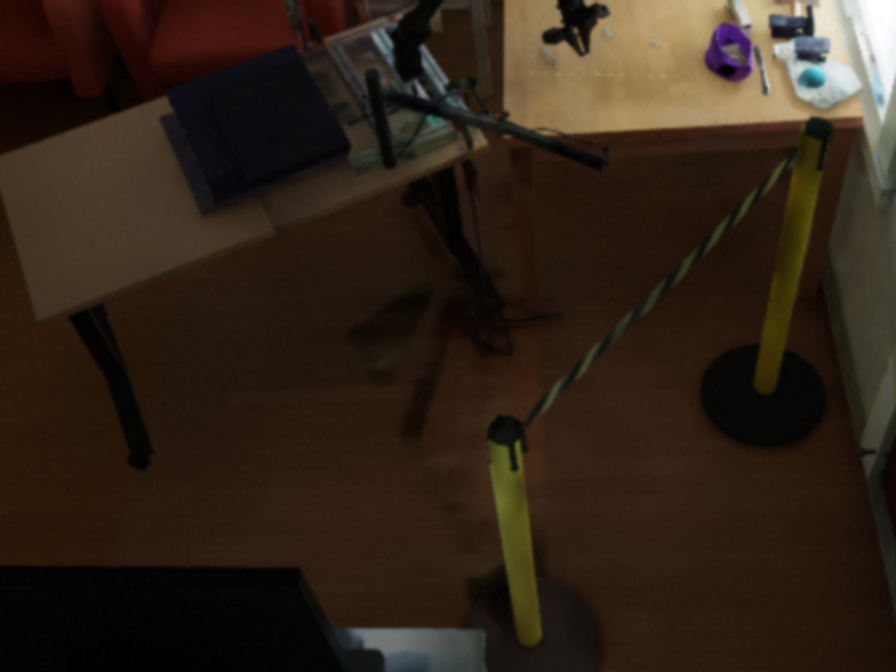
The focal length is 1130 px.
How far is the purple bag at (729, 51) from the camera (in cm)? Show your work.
Physical span ≈ 12.1 cm
Edge pixels: (709, 44), (751, 60)
Span in the image = √((751 - 709)² + (60 - 44)²) = 45 px
Depth = focal length · physical span / span in the image = 1130 · 12.1 / 45 = 303.8 cm
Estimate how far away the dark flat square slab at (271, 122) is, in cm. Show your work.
Physical span ≈ 26.1 cm
Edge pixels: (227, 140), (326, 102)
Span in the image = √((326 - 227)² + (140 - 102)²) = 106 px
Depth = focal length · physical span / span in the image = 1130 · 26.1 / 106 = 278.2 cm
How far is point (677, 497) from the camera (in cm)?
306.6
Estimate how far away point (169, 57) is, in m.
3.656
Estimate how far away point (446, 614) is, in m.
2.932
